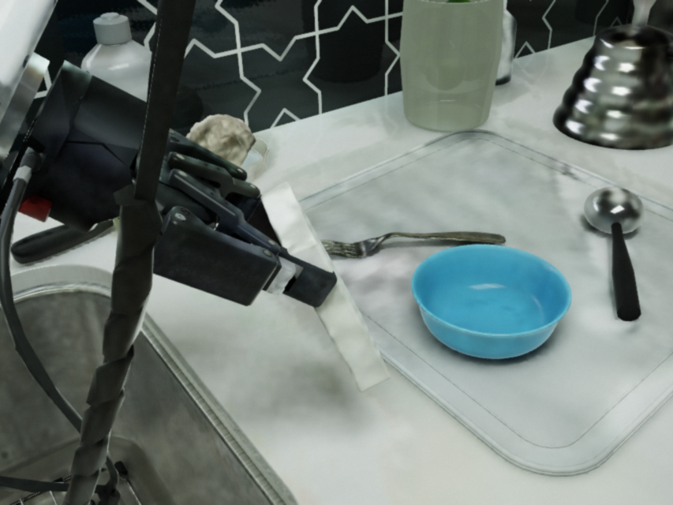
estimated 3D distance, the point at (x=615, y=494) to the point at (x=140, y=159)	386 millimetres.
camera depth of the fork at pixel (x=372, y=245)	662 millimetres.
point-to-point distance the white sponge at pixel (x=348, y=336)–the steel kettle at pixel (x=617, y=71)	566 millimetres.
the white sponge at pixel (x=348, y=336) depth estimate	419 millimetres.
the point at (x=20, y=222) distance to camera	736 millimetres.
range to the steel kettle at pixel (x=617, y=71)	823 millimetres.
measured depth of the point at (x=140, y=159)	159 millimetres.
